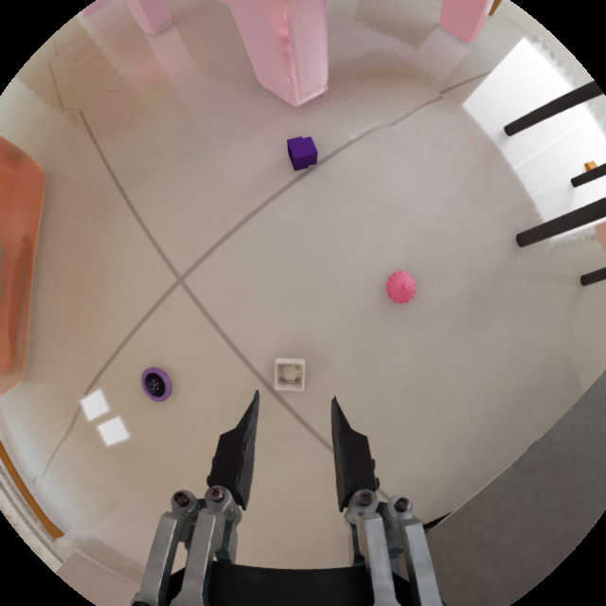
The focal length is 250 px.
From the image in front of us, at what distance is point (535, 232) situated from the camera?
0.167 m

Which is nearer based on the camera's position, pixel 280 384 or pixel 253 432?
pixel 253 432

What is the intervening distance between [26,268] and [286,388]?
1.131 feet

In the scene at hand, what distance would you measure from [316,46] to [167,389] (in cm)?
31.7

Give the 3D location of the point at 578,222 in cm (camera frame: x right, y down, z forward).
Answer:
(23.8, -7.0, 11.6)

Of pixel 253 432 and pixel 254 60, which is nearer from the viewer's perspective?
pixel 253 432

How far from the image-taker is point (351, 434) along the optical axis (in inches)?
3.85

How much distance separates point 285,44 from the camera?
0.398 feet

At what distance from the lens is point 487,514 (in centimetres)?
9.2

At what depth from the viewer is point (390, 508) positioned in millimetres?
63

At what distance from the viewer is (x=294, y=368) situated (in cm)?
18.2

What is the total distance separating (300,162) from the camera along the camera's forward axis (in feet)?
0.603

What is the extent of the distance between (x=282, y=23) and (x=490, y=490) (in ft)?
1.199

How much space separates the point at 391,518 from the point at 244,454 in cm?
6.2

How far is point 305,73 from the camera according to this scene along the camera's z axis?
0.507ft

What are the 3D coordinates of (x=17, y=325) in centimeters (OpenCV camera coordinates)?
(-34.6, 2.7, 16.3)

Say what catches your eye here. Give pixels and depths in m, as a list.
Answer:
- purple block (309,154): 0.176 m
- stool (517,123): 0.172 m
- white square block (292,371): 0.182 m
- pink round toy (401,292): 0.186 m
